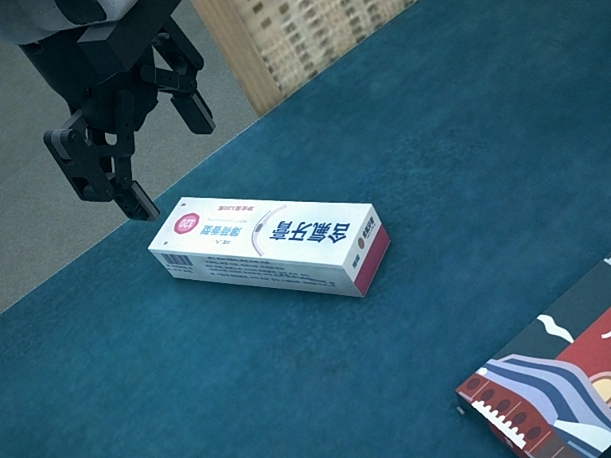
Query: How far does the spot at pixel [317, 7] lie from the point of view of this shot (centimeters)? Round it. Spell it out.
Result: eighty-nine centimetres
Query: The spot at pixel [21, 17] is less than 100 centimetres from camera, true? Write 1 for yes and 0 for no.
Result: 1
Query: Does the spot at pixel [601, 324] lie beyond 40 centimetres of the camera? Write 1 for yes and 0 for no.
Result: 1
Query: How far is the spot at pixel [121, 162] from where the picture was taken (centimeters)? Round it. Spell it out.
Result: sixty-four centimetres
Query: The spot at pixel [107, 118] is how far from the camera (centimeters)? Round it. Spell it out.
Result: sixty-three centimetres
Query: Depth of the spot at pixel [125, 200] from the viewer (centimeters)? Round it. Spell it out.
Result: sixty-six centimetres
Query: I'd like to know the distance between the spot at pixel [107, 118] and the spot at pixel [121, 162]. Answer in centimeters. Round it. Spell it out.
Result: three centimetres
Query: Is the spot at pixel [283, 269] nearer than 30 centimetres to the camera or not? Write 1 for yes and 0 for no.
Result: 0
